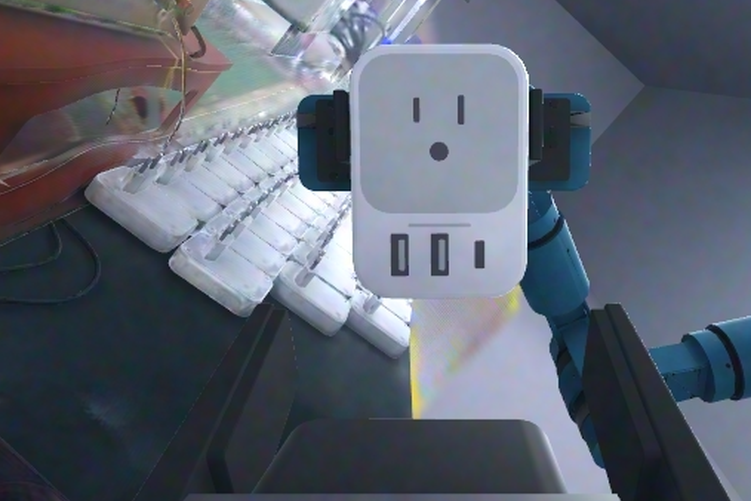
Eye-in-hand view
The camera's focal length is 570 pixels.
(1) If the end effector travels 6 centimeters straight along where it's pointed, does it stop short of the point at 34,411? Return a boolean.
Solution: true
(2) If the end effector travels 10 centimeters straight along where it's pointed, does it stop short of the white adapter at 474,137? Return a boolean.
Solution: false
(3) If the end effector travels 10 centimeters straight along where it's pointed, does it stop short of the point at 151,357? Return a boolean.
Solution: true
(4) Is the white adapter at 474,137 leftward or rightward of the gripper? Tell me briefly.
Solution: The white adapter at 474,137? right.
(5) Where is the point at 151,357 left-right relative to the gripper fingers, and how far? Answer in centimetres. Answer in a sentence.
Solution: It's 20.7 centimeters left.
